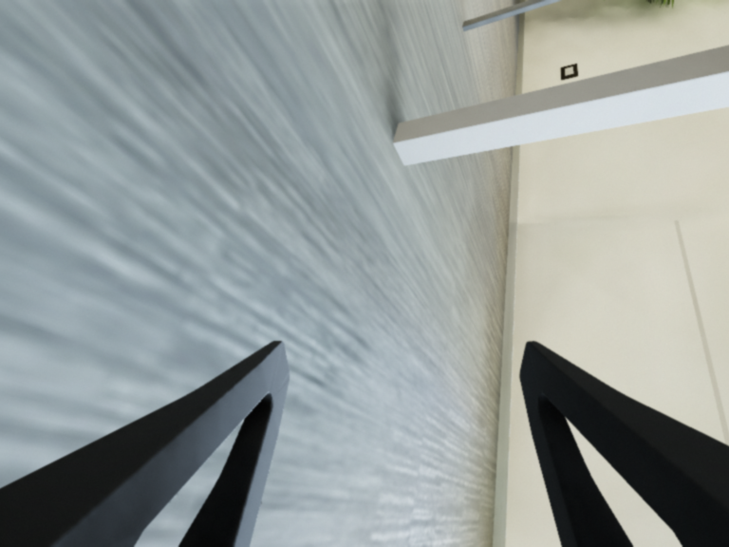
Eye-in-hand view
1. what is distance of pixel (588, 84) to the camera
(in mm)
448mm from the camera.
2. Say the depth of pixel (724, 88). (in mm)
About 377mm.
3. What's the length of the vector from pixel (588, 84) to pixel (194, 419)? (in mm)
It's about 571mm.
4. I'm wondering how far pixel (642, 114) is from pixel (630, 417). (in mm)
roughly 531mm
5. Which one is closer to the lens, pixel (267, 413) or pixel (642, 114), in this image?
Pixel (267, 413) sits closer.
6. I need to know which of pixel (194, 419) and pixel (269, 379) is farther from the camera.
Pixel (269, 379) is deeper.
